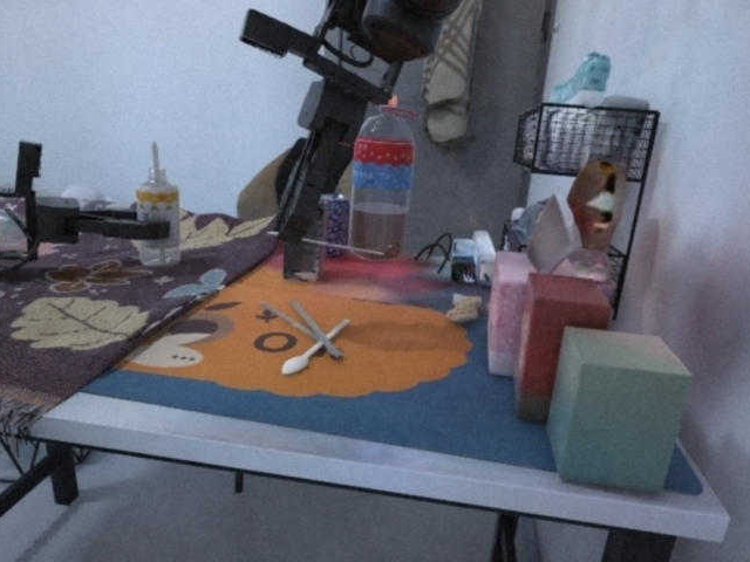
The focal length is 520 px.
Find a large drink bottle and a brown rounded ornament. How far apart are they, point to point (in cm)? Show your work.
Large drink bottle: at (372, 171), depth ≈ 91.7 cm
Brown rounded ornament: at (588, 211), depth ≈ 66.1 cm
Difference across the image ≈ 29.8 cm
Depth difference = 91.7 − 66.1 = 25.6 cm
Straight-line distance = √(difference across the image² + depth difference²) = √(29.8² + 25.6²) = 39.3 cm
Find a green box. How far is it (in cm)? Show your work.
Pixel: (592, 402)
Edges: (605, 484), (631, 333)
Size in the image = √((631 − 605)² + (484 − 333)²) = 153 px
Actual size ≈ 12.4 cm
Depth = focal length × actual size / size in the image = 520 × 12.4 / 153 = 42.1 cm
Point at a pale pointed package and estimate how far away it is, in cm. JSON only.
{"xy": [559, 227], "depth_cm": 57.3}
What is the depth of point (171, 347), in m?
0.601
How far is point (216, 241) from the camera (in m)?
1.019
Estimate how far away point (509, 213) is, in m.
2.240
